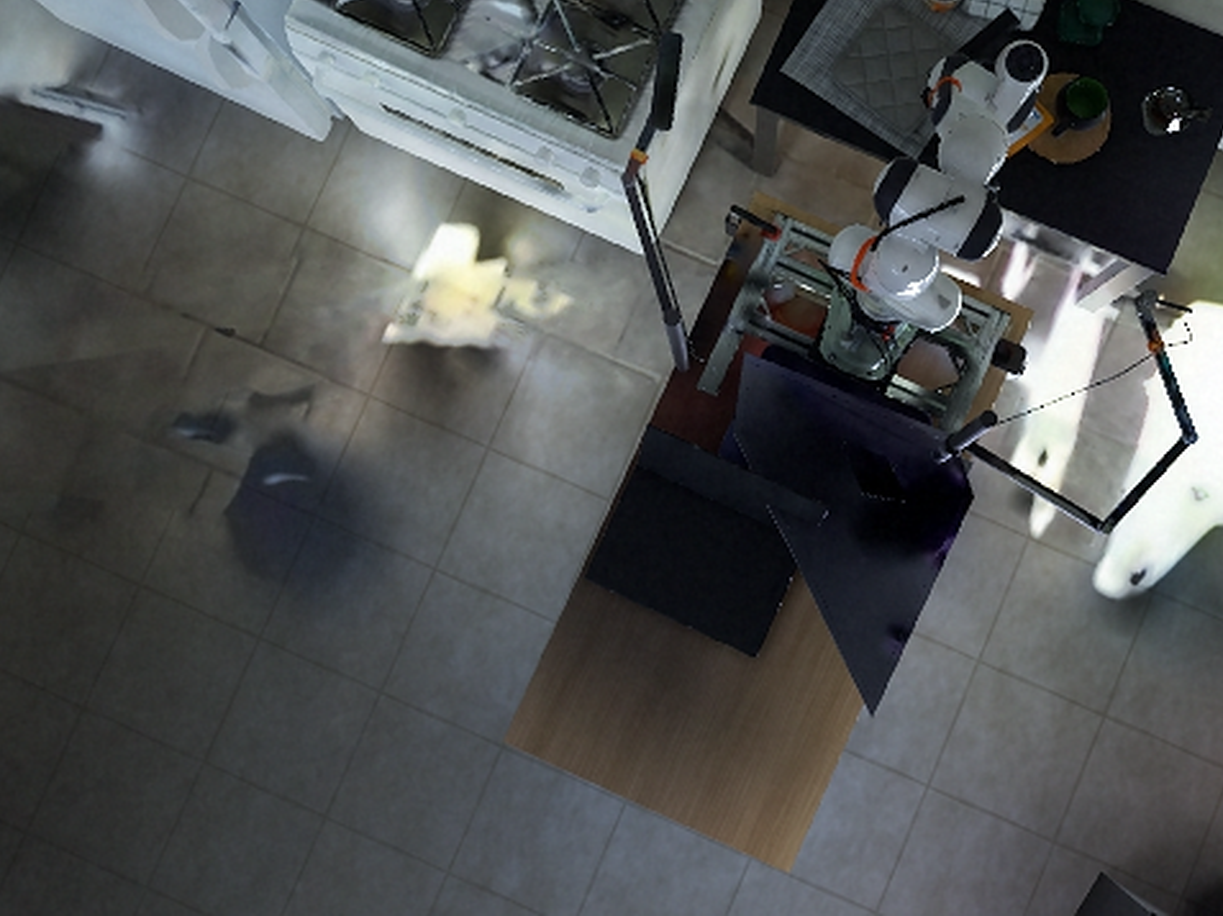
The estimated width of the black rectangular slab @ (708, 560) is 0.4 m.
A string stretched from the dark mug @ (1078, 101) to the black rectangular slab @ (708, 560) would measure 1.2 m.
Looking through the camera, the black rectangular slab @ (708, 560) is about 3.8 m away.
